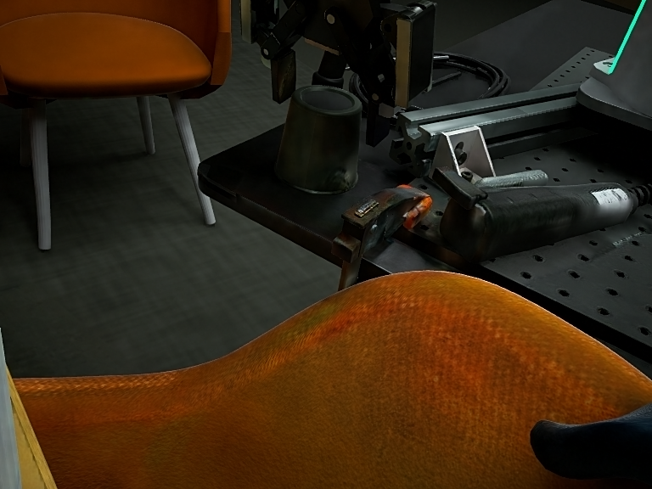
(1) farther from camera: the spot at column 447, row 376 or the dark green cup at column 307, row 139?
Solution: The dark green cup at column 307, row 139
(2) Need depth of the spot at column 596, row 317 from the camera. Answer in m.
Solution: ~0.38m
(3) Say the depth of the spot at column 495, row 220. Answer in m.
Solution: ~0.38m
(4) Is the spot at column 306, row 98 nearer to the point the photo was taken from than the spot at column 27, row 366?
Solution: Yep
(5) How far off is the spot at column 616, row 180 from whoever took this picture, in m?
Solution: ~0.53m
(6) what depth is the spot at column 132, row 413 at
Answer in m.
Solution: ~0.41m
